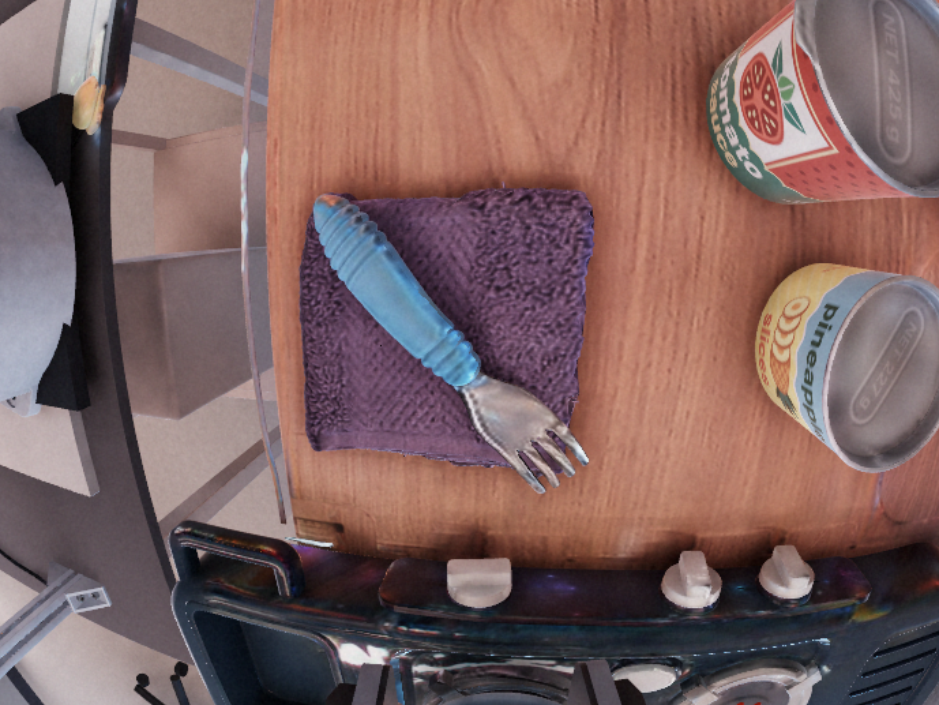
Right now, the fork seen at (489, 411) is ten centimetres from the gripper tips.
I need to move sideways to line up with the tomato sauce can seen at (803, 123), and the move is eight centimetres right.
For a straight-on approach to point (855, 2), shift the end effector ten centimetres right and seventeen centimetres up.
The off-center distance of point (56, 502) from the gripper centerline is thirty centimetres left.
